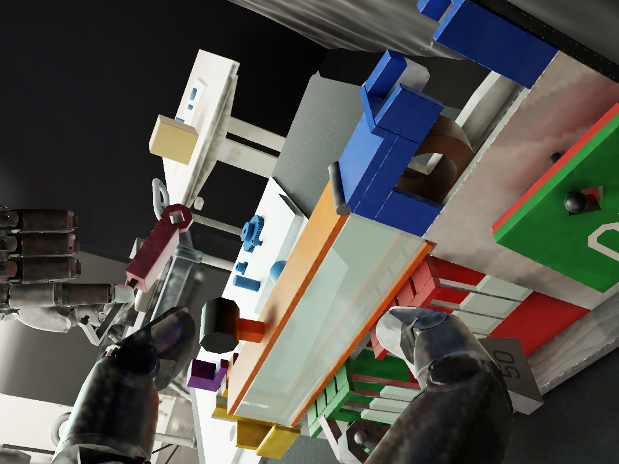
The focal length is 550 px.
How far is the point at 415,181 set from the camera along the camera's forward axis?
0.251 m

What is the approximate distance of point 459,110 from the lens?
0.483m

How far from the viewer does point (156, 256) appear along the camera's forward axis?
0.452 meters

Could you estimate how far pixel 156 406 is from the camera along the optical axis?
14.5 centimetres

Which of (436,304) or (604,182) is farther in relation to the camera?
(436,304)

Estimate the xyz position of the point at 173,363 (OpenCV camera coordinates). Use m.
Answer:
(-0.039, 0.038, 0.157)

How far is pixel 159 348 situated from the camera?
0.156 meters

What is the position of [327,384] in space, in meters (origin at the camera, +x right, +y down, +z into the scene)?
(0.011, 0.093, 0.336)

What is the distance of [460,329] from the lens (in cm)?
14.5

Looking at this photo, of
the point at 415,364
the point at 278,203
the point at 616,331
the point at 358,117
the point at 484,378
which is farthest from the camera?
the point at 278,203

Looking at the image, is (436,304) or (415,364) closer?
(415,364)

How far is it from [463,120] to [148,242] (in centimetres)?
30.3

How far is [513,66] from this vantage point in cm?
19.2

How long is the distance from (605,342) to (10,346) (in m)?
1.763

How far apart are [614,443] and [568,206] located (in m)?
0.149

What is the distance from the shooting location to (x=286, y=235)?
2.363ft

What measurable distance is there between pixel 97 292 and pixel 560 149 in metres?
0.327
